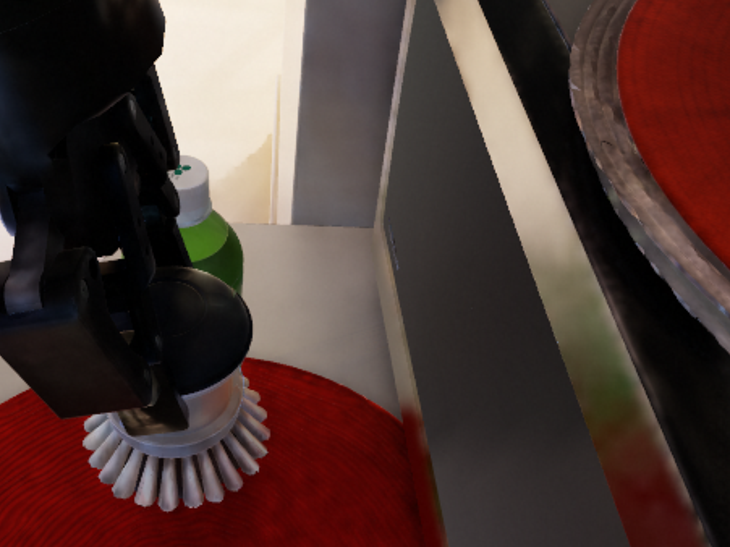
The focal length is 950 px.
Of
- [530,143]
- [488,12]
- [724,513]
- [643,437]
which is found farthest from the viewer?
[488,12]

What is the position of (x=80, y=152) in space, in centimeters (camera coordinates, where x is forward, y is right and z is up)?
(24.5, -7.5, 3.2)

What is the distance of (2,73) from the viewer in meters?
0.21

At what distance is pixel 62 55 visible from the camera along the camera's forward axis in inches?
8.51

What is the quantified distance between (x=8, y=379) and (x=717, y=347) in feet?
1.58

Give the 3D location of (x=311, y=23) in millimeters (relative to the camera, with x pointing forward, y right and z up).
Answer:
(647, -37, 170)

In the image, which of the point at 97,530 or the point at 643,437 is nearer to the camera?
the point at 643,437

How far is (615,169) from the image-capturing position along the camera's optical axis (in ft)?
1.04

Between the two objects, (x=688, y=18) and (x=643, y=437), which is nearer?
(x=643, y=437)

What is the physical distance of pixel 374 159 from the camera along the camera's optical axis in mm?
729

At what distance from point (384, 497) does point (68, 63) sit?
420mm

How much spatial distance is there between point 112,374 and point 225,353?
0.07 meters

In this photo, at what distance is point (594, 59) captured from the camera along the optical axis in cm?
36.8

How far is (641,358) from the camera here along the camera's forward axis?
27.9 cm

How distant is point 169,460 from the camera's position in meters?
0.34

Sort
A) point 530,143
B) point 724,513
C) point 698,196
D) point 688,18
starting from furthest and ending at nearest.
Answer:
point 688,18, point 530,143, point 698,196, point 724,513

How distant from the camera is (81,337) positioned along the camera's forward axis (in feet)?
0.75

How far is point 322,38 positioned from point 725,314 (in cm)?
43.7

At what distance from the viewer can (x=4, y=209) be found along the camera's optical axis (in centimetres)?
23.6

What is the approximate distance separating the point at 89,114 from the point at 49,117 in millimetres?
10

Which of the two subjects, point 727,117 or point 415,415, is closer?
point 727,117

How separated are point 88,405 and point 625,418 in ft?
0.50

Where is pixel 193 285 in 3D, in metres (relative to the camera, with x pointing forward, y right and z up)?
(0.330, -0.060, -0.004)
